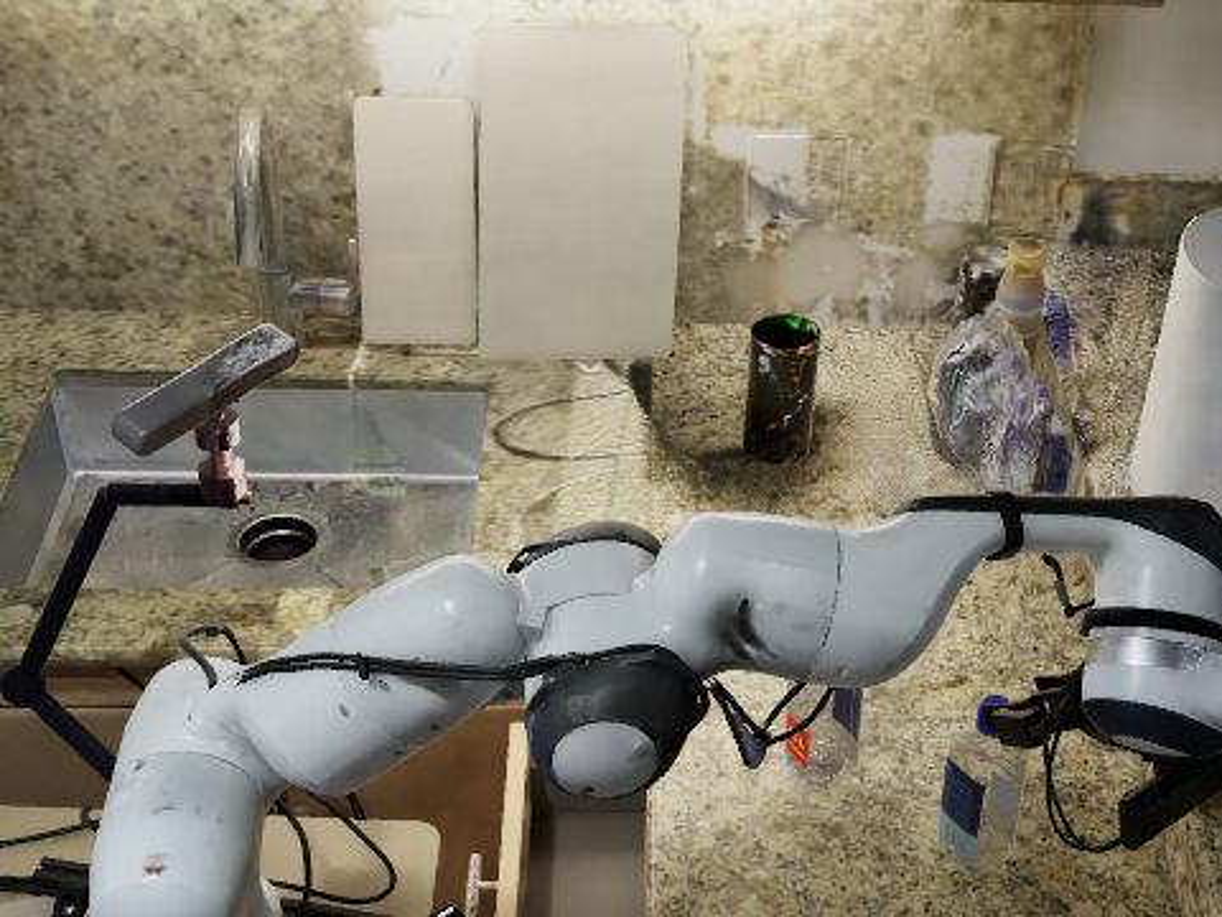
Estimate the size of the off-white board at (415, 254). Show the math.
True span ≈ 30.7 cm
Edges: (412, 97), (418, 343)
Span in the image = √((418 − 412)² + (343 − 97)²) = 246 px
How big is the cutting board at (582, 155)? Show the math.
True span ≈ 40.7 cm
Edges: (582, 25), (582, 359)
Span in the image = 359 − 25 = 334 px
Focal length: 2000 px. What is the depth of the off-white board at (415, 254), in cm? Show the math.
Depth = focal length × true span ÷ span in the image = 2000 × 30.7 ÷ 246 = 249.6 cm
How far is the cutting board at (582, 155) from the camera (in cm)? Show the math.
Depth = focal length × true span ÷ span in the image = 2000 × 40.7 ÷ 334 = 243.7 cm
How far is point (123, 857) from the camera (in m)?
1.33
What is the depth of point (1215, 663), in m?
1.40
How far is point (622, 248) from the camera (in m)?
2.38
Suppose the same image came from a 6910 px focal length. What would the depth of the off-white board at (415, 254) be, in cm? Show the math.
Depth = focal length × true span ÷ span in the image = 6910 × 30.7 ÷ 246 = 862.3 cm
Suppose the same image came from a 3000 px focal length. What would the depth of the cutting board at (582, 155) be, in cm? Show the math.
Depth = focal length × true span ÷ span in the image = 3000 × 40.7 ÷ 334 = 365.6 cm
